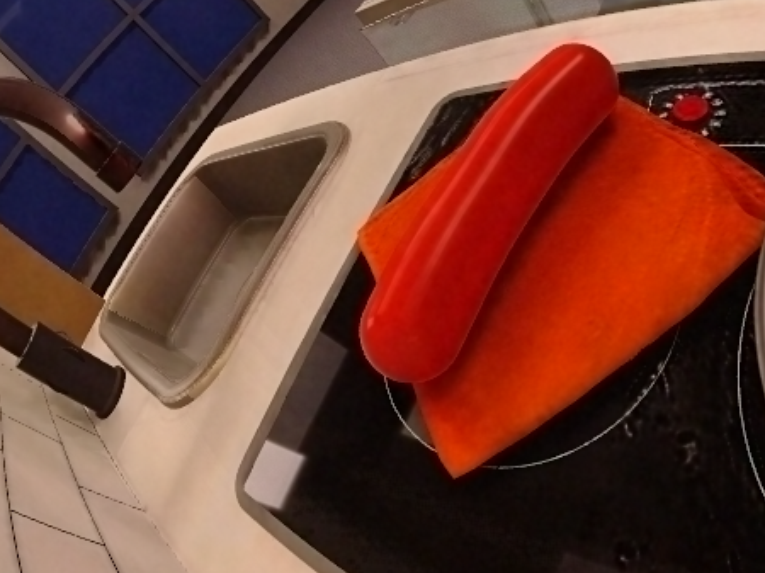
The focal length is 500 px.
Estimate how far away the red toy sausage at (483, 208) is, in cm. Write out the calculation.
Real size: about 2.5 cm
Edge pixels: (439, 180), (520, 231)
Size in the image = sqrt((520 - 439)^2 + (231 - 180)^2) = 96 px
Depth = focal length * real size / size in the image = 500 * 2.5 / 96 = 13.0 cm
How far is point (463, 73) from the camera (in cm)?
23.6
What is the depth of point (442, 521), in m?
0.11
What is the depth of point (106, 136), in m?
0.20
